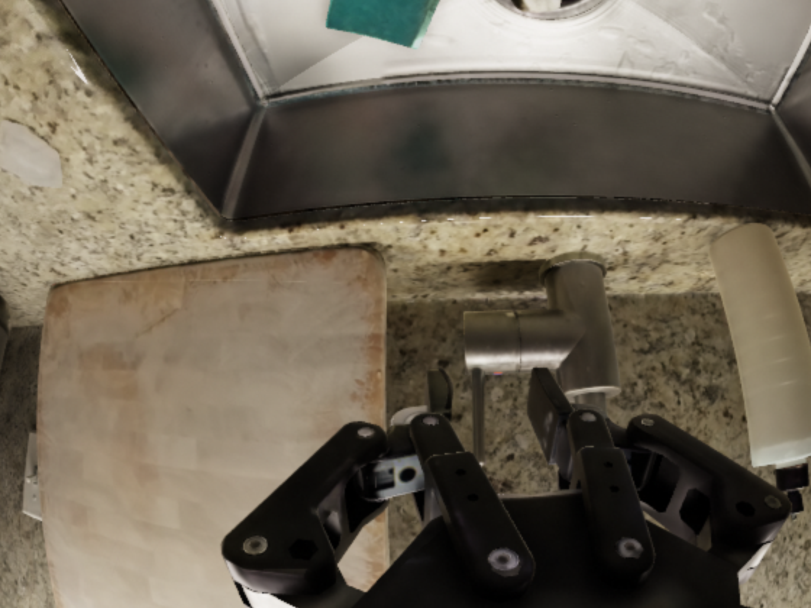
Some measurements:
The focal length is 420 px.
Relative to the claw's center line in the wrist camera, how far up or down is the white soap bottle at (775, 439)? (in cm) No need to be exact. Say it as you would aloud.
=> six centimetres down
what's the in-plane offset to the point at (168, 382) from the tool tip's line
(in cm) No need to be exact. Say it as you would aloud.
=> twenty-two centimetres left / six centimetres down
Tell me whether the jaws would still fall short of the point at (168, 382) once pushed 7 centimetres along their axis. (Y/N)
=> Y
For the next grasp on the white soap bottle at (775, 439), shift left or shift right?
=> right
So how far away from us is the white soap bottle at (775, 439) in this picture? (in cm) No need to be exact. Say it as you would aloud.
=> twenty centimetres
